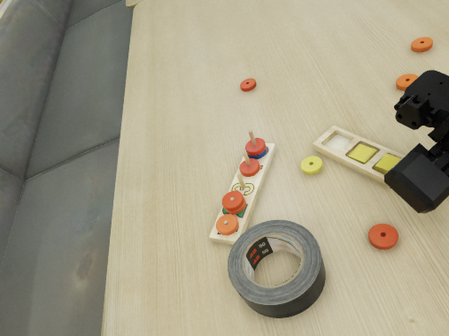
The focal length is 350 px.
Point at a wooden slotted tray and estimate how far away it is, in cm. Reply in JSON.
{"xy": [334, 142], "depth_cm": 60.4}
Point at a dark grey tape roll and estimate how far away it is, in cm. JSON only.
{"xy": [297, 290], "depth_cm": 42.4}
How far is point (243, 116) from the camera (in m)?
0.740
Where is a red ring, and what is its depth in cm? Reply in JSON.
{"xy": [390, 231], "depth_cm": 46.6}
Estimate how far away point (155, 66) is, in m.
1.022
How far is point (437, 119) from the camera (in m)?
0.369
